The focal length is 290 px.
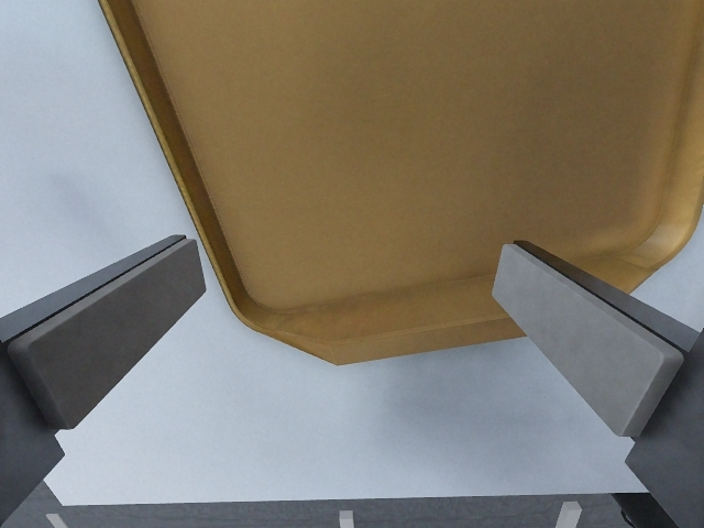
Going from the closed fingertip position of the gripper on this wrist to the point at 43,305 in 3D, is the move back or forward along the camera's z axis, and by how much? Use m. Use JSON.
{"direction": "back", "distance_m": 0.039}

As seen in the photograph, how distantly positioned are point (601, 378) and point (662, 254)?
0.698 ft

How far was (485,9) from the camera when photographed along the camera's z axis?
0.496 ft

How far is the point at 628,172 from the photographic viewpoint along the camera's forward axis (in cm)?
18.2

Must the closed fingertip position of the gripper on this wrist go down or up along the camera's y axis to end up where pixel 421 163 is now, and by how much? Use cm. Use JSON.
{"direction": "up", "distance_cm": 6.4}

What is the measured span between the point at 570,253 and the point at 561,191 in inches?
1.81

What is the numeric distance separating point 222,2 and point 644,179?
26.7 centimetres

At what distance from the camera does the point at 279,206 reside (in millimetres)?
193

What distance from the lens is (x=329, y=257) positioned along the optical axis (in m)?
0.207

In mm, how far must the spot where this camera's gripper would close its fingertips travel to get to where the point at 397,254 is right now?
121

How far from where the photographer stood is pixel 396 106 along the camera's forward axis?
0.555 ft

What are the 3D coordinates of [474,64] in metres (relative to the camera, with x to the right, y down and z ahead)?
(0.068, -0.110, 0.161)

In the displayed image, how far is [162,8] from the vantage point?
15.3 centimetres

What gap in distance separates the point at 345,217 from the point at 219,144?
8.9cm

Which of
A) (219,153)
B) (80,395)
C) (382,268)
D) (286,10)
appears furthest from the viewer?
(382,268)

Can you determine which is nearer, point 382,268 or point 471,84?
point 471,84

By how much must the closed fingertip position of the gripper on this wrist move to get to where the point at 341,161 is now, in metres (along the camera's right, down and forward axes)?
(-0.006, -0.065, 0.093)

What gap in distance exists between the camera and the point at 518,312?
0.252 ft

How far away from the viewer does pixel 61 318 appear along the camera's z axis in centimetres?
4.7

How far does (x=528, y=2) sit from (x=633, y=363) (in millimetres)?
189

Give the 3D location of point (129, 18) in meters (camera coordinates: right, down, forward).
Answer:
(-0.114, -0.126, 0.149)

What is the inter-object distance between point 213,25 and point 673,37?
0.245 m

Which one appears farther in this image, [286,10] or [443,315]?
[443,315]

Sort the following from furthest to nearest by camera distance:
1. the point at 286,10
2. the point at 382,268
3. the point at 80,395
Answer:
the point at 382,268 > the point at 286,10 > the point at 80,395

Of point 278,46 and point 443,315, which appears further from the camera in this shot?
point 443,315

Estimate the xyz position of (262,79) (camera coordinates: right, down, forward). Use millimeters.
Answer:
(-51, -104, 165)

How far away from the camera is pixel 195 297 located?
85 millimetres
